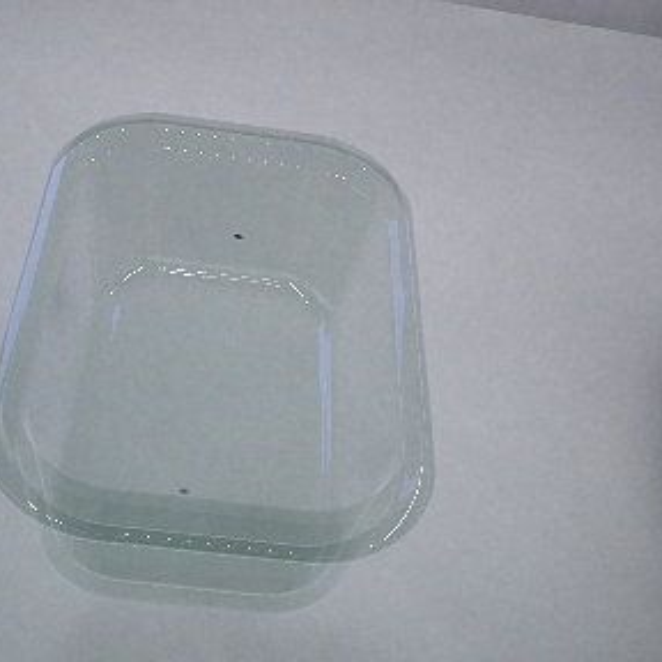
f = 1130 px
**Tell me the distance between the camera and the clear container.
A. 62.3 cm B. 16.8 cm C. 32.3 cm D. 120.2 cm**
C.

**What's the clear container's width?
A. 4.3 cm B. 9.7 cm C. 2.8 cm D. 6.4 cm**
B.

